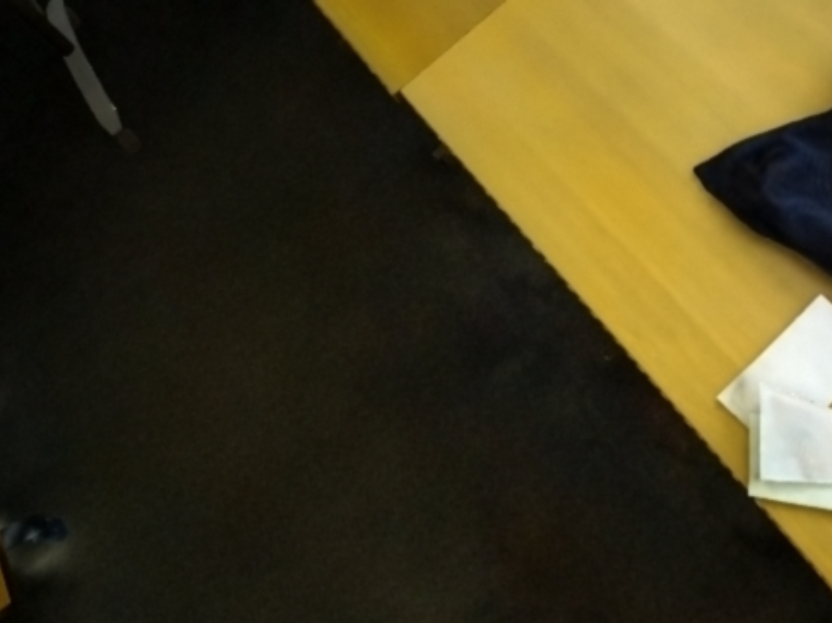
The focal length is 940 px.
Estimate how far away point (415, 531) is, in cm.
215.5
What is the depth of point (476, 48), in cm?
159.7
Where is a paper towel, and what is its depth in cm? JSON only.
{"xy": [824, 440], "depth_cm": 117.1}
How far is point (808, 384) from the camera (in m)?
1.22
